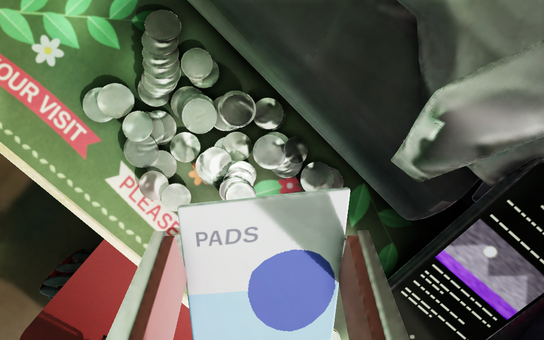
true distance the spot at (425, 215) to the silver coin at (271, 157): 5 inches
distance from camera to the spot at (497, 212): 8 inches
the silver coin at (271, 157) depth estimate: 9 inches
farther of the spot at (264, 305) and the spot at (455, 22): The spot at (455, 22)
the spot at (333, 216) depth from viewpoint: 4 inches
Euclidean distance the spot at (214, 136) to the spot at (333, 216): 6 inches
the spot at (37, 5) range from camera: 9 inches
